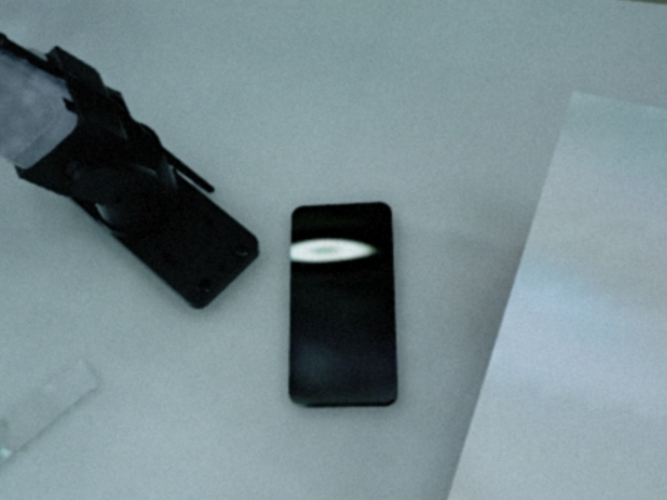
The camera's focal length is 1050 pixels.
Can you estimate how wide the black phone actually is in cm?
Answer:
7.4 centimeters.
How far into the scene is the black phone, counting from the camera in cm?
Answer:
74.0 centimeters.
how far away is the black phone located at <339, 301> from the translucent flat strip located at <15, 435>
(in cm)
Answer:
24.9 centimeters.
